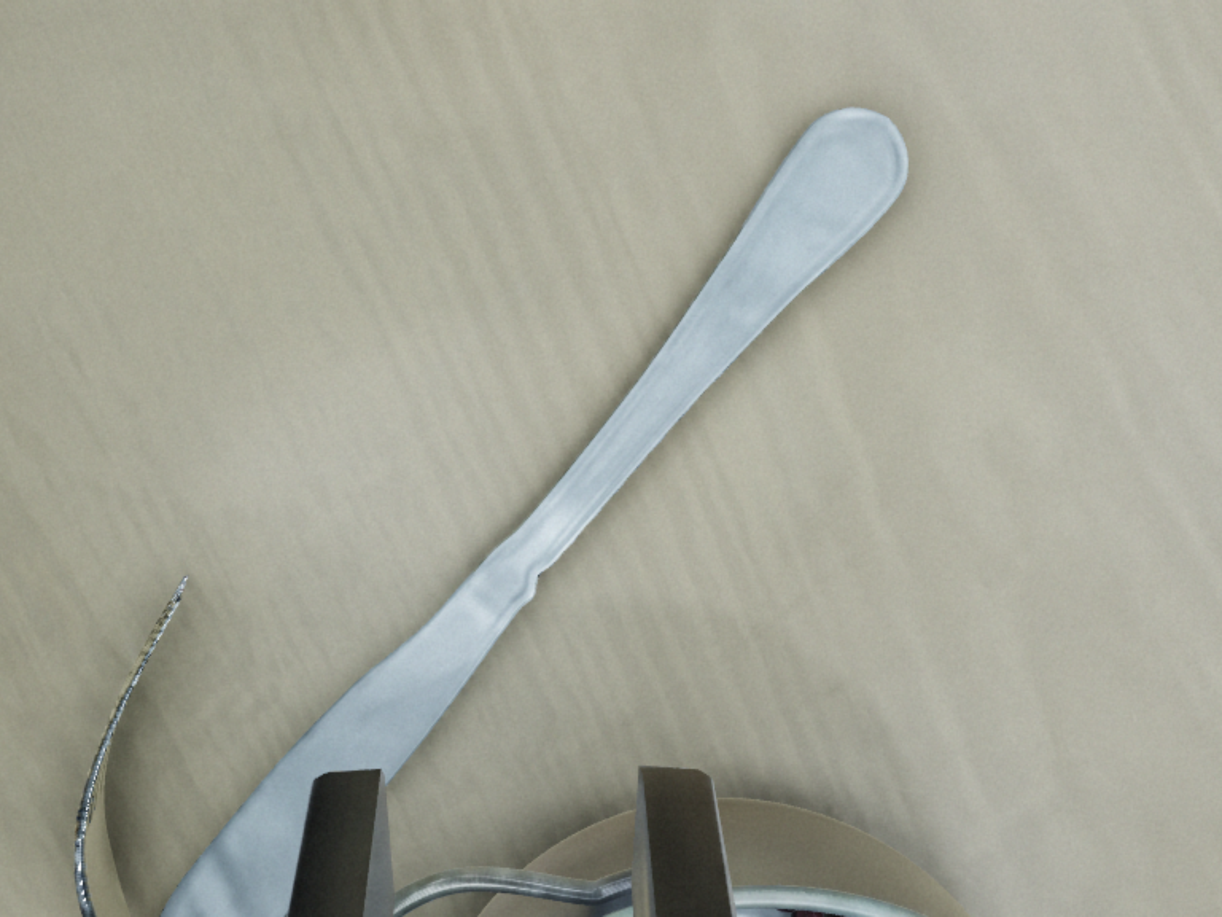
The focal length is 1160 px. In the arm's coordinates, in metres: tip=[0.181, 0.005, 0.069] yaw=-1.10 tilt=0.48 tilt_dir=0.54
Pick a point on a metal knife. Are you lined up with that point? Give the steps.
Metal knife: at (718, 328)
Going straight down, the gripper lands at: (534, 600)
Error right in the image ≈ 0.033 m
Error up in the image ≈ 0.052 m
Image right, in the arm's axes = (cos(yaw), sin(yaw)) = (cos(-1.10), sin(-1.10)) = (0.454, -0.891)
Image up, in the arm's axes = (-sin(yaw), cos(yaw)) = (0.891, 0.454)
Move = error right × image right + error up × image up = 0.033 × (0.454, -0.891) + 0.052 × (0.891, 0.454) = (0.061, -0.006) m
Target = tip + move = (0.181, 0.005) + (0.061, -0.006) = (0.242, -0.001) m
Distance to move = √(0.061² + (-0.006)²) = 0.061 m
Lined up (within 0.02 m)? 0.061 ≥ 0.02, so no
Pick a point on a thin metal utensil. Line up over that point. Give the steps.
Thin metal utensil: at (93, 842)
Going straight down, the gripper lands at: (534, 600)
Error right in the image ≈ -0.081 m
Error up in the image ≈ -0.042 m
Image right, in the arm's axes = (cos(yaw), sin(yaw)) = (cos(-1.10), sin(-1.10)) = (0.454, -0.891)
Image up, in the arm's axes = (-sin(yaw), cos(yaw)) = (0.891, 0.454)
Move = error right × image right + error up × image up = -0.081 × (0.454, -0.891) + (-0.042) × (0.891, 0.454) = (-0.074, 0.053) m
Target = tip + move = (0.181, 0.005) + (-0.074, 0.053) = (0.107, 0.058) m
Distance to move = √((-0.074)² + 0.053²) = 0.091 m
Lined up already (within 0.02 m)? 0.091 ≥ 0.02, so no
